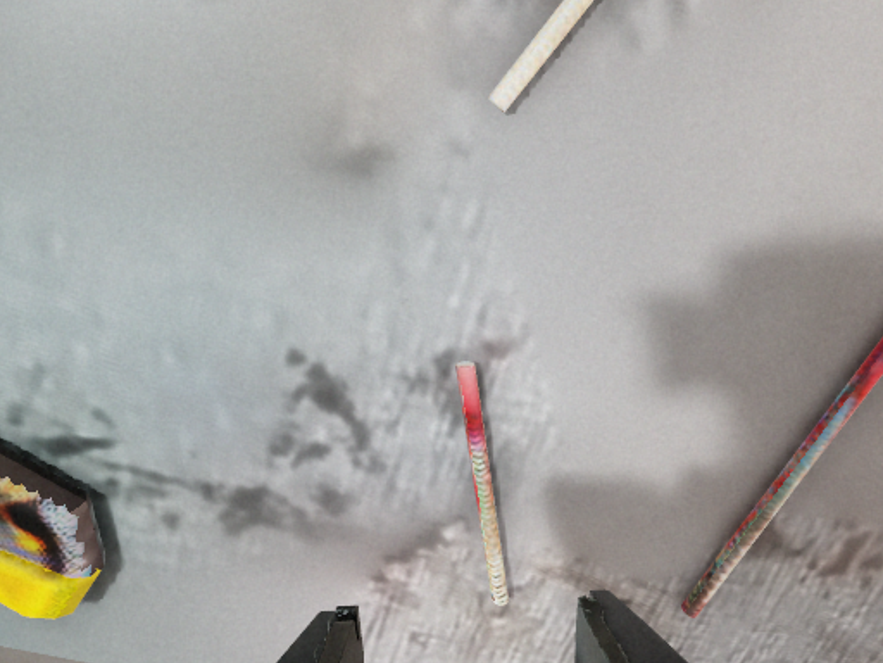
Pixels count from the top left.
1. closer to the fingers: the thin stick seen at [463, 368] or the loose stick seen at [540, 44]
Tell me briefly.
It would be the thin stick.
